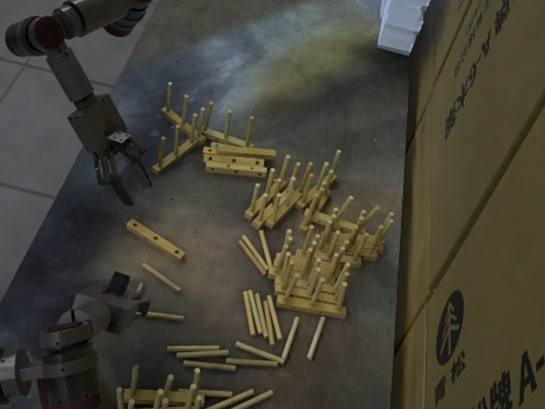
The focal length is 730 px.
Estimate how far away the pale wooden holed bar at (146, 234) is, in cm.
150.4
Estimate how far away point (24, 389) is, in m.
0.936
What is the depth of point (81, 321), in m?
0.957
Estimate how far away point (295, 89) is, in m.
1.882
